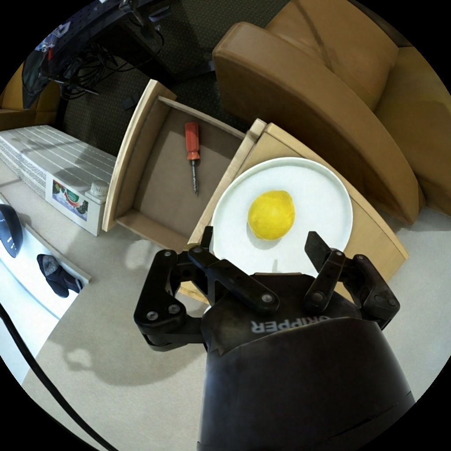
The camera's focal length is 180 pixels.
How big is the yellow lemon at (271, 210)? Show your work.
True span: about 7.0 cm
Edges: (271, 190), (271, 240)
Span in pixels = 240 - 190 = 50 px
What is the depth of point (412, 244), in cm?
35.3
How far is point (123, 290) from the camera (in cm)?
40.7
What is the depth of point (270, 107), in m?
0.370
